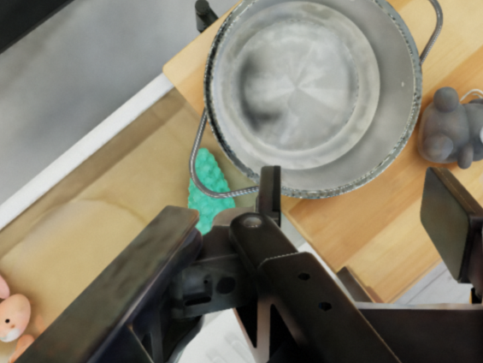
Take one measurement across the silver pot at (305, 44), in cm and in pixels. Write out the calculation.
True span ≈ 12.8 cm
Opposite edges: (204, 73), (419, 110)
Span in the image = sqrt((419 - 204)^2 + (110 - 73)^2) = 218 px
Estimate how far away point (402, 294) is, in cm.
36.2
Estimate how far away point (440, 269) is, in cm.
35.7
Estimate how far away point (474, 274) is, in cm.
12.7
